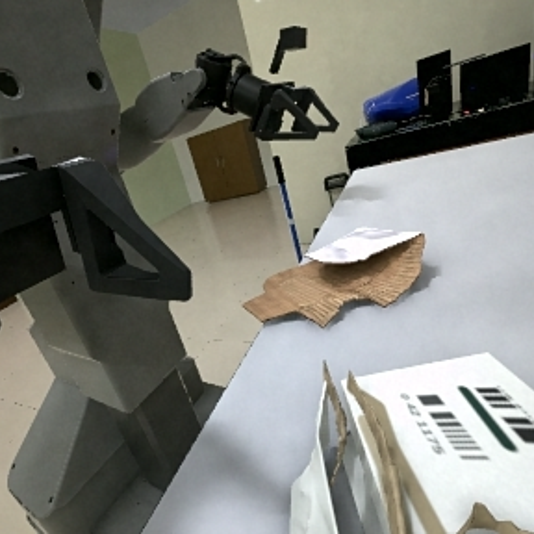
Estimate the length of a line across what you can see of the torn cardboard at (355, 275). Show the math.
Real size ≈ 14.2 cm
Endpoints: (261, 321), (424, 242)
Size in the image = √((424 - 261)² + (321 - 242)²) = 181 px
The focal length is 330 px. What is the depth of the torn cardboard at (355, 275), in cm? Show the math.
Depth = focal length · real size / size in the image = 330 · 14.2 / 181 = 25.9 cm
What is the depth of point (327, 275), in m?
0.299
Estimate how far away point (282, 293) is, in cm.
28.5
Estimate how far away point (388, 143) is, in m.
1.293
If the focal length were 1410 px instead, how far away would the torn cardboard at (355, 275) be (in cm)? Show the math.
Depth = focal length · real size / size in the image = 1410 · 14.2 / 181 = 110.6 cm
